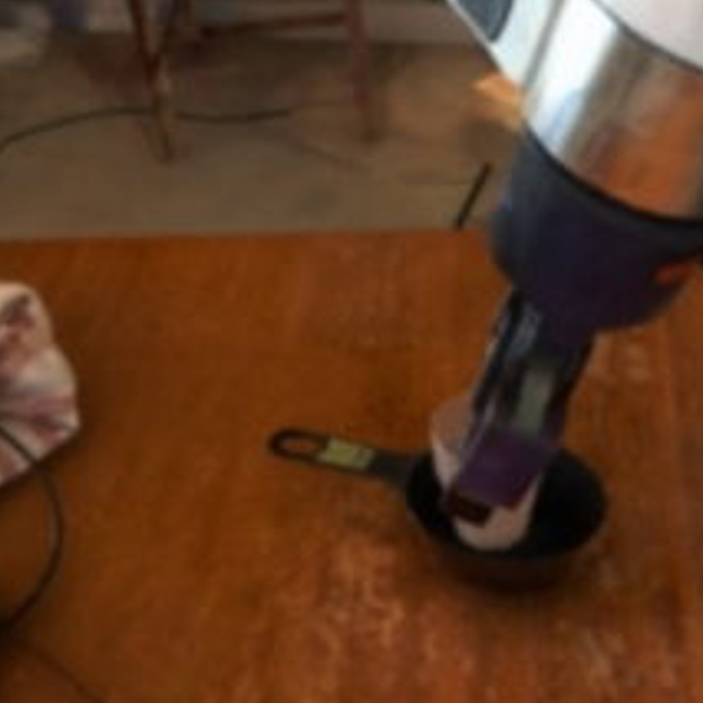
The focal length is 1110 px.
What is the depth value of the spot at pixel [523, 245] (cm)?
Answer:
38.3 cm
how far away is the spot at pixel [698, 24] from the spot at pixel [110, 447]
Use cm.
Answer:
40.7 cm
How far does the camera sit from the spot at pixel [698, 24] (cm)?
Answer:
30.7 cm
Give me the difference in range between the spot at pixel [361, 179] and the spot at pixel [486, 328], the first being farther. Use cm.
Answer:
173.6 cm
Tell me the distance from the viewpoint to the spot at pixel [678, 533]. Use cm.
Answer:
52.2 cm
